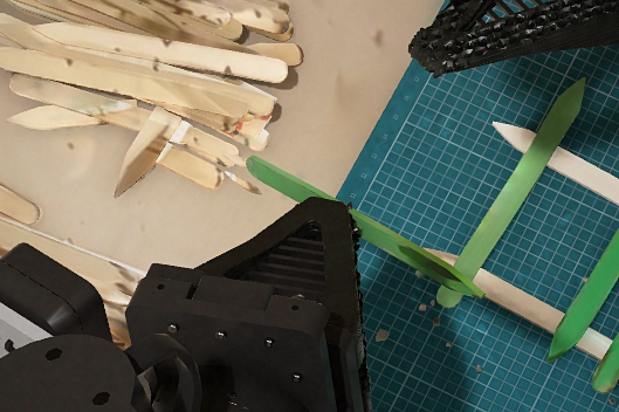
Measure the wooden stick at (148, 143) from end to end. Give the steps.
Actual size ~ 4.3 cm
Edge pixels: (114, 198), (169, 112)
Apparent size = sqrt((169 - 114)**2 + (198 - 112)**2) = 102 px
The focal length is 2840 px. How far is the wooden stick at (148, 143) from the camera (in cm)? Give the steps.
Distance = focal length * actual size / apparent size = 2840 * 4.3 / 102 = 119.7 cm
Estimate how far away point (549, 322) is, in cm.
113.7
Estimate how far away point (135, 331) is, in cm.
90.4
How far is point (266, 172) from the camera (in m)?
1.002
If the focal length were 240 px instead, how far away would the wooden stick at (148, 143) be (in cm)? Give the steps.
Distance = focal length * actual size / apparent size = 240 * 4.3 / 102 = 10.1 cm
